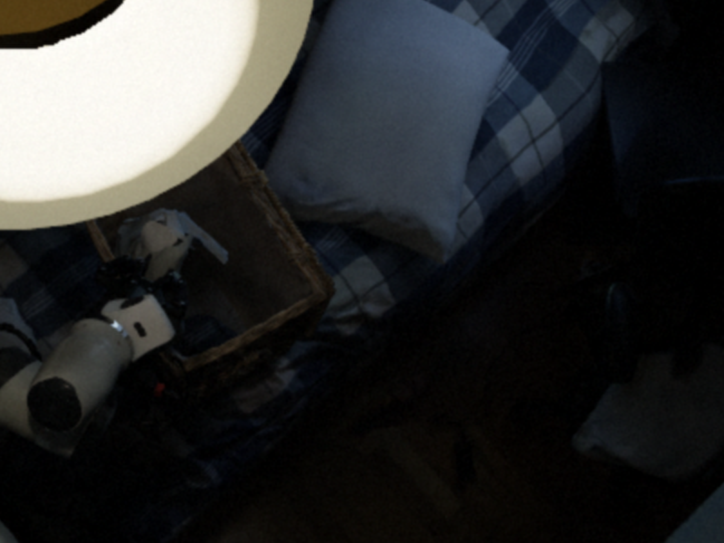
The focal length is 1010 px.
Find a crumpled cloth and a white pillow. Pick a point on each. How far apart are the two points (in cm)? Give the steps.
Crumpled cloth: pixel (183, 227), depth ≈ 152.8 cm
White pillow: pixel (404, 113), depth ≈ 234.0 cm
Difference in the image plane ≈ 55.1 cm
Depth difference = 234.0 − 152.8 = 81.2 cm
Total distance = √(difference in the image plane² + depth difference²) = √(55.1² + 81.2²) = 98.1 cm
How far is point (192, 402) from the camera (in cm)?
222.3
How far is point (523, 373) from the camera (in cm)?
303.8
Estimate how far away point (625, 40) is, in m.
2.638
